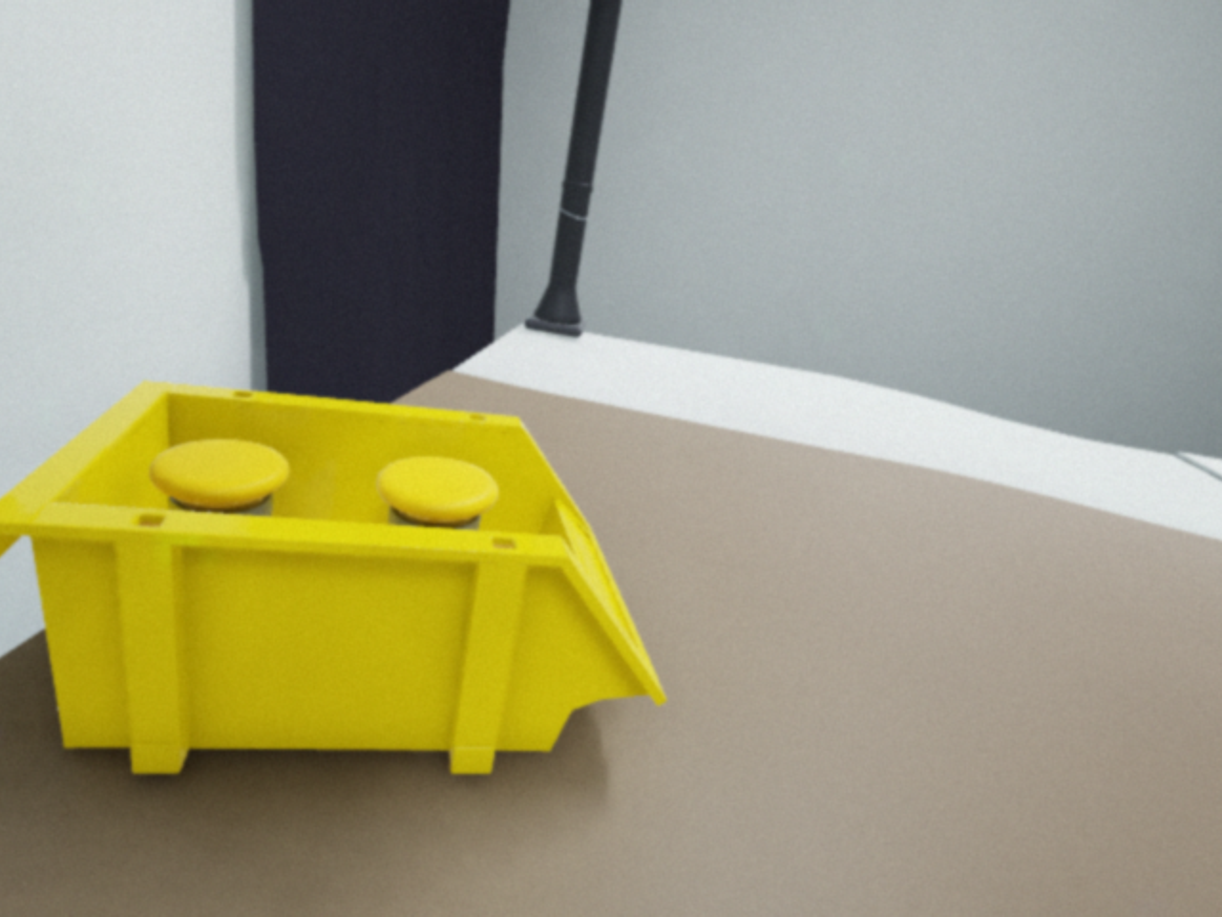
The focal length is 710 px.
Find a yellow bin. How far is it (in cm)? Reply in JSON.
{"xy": [147, 660], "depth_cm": 18.4}
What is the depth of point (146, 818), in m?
0.185
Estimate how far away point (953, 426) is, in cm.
73.7
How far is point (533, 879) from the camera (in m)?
0.186
